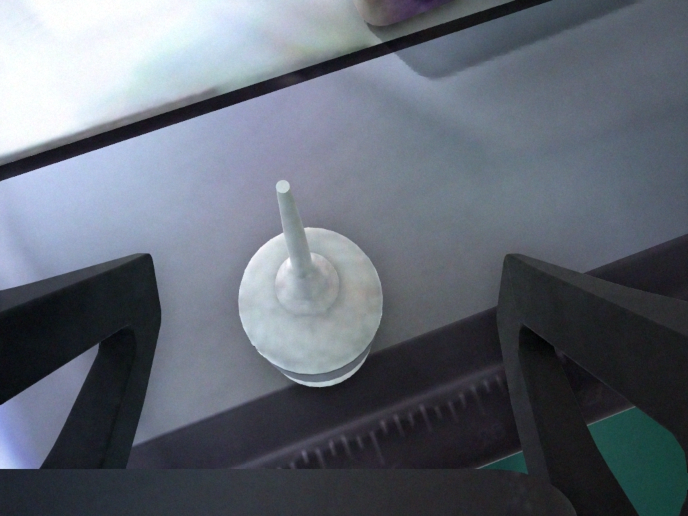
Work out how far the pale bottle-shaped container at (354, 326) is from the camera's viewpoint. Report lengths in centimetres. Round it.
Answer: ~10 cm
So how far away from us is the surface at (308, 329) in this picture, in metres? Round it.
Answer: ~0.10 m
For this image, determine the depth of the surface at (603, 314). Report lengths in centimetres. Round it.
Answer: ~7 cm
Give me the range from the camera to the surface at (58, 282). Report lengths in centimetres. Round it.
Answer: ~8 cm
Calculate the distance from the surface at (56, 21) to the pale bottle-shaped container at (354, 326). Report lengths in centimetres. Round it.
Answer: ~13 cm
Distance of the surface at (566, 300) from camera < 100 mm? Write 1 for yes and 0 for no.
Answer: 1
